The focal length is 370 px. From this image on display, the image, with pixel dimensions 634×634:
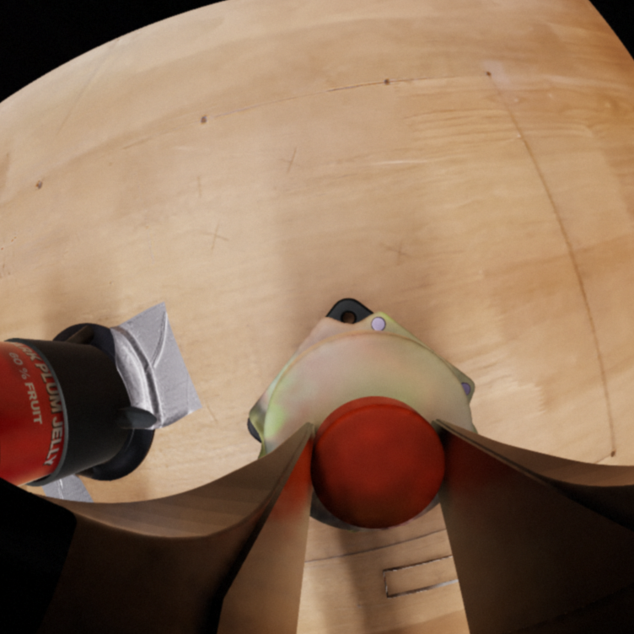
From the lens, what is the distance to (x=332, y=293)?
0.21 m

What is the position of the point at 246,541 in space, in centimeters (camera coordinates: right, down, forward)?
(-0.8, 2.6, 3.7)

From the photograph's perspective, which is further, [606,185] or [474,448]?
[606,185]

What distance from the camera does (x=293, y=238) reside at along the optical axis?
214 millimetres

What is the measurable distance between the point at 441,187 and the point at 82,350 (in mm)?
241

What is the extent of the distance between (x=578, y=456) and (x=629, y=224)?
18.0 centimetres

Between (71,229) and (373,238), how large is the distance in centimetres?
21.6

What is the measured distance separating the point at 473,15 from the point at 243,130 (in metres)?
0.24

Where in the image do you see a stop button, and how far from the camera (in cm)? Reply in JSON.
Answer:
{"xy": [361, 478], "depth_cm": 9.4}

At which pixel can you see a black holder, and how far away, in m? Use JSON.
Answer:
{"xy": [103, 416], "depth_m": 0.170}

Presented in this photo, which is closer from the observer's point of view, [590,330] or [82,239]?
[590,330]

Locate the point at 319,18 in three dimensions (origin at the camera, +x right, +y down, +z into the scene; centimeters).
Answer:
(-0.1, -24.5, 23.2)

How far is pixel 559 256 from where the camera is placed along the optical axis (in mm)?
205

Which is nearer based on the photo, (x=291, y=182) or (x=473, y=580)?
(x=473, y=580)

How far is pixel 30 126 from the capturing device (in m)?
0.24

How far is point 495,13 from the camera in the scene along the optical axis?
0.23 m

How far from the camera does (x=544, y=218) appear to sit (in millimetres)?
208

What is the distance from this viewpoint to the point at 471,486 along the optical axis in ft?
0.25

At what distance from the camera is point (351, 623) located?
0.19 metres
